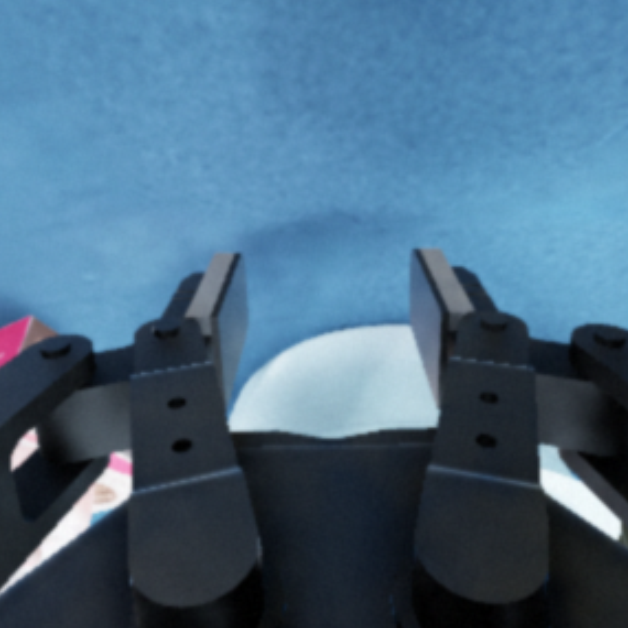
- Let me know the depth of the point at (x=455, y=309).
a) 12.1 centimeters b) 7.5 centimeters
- a
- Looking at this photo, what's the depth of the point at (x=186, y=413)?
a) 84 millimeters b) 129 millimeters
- a
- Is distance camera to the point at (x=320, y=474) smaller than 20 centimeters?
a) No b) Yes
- b
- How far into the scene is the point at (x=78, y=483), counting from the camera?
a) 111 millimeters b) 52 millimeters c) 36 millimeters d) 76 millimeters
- a
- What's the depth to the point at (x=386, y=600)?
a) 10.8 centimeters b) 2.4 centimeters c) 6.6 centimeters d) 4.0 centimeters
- c
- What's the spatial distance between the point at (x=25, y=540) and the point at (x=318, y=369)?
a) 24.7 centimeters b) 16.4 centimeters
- a
